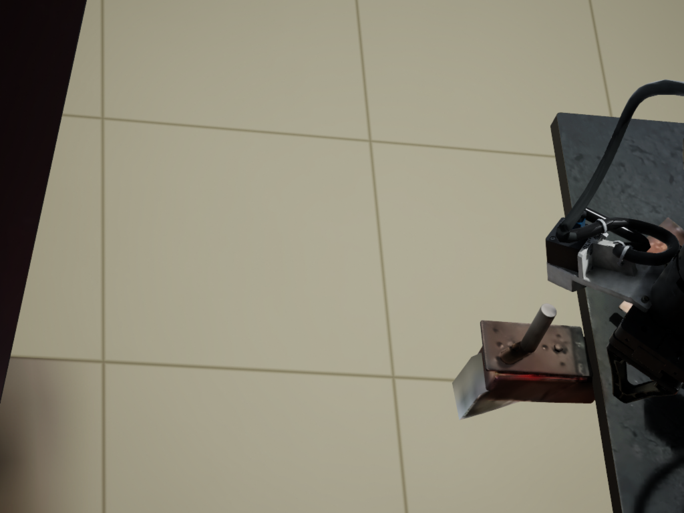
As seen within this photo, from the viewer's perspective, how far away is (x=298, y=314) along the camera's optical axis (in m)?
2.56

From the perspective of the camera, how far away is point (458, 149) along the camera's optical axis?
2.78 m

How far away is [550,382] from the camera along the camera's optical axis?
5.228 ft

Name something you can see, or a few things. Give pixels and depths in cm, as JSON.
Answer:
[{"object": "brown metal block", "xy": [552, 373], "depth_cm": 158.8}]

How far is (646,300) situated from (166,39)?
1.53 meters

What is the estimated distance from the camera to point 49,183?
2.57 m

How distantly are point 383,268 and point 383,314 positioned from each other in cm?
7.8

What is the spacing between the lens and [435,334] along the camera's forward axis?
2.59 meters

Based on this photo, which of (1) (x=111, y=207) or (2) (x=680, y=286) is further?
(1) (x=111, y=207)

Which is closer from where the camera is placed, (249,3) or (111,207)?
(111,207)

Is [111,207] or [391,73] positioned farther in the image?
[391,73]

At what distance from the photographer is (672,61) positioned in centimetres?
299.1

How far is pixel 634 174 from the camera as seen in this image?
1.71 meters

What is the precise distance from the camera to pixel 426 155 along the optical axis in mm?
2761

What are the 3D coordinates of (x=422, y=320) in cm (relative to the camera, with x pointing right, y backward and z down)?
(11.5, -260.0, 9.1)

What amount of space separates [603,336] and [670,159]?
0.736 feet

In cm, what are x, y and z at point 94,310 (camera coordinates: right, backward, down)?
(-33.7, -248.1, 7.3)

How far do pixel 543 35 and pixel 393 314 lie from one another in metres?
0.62
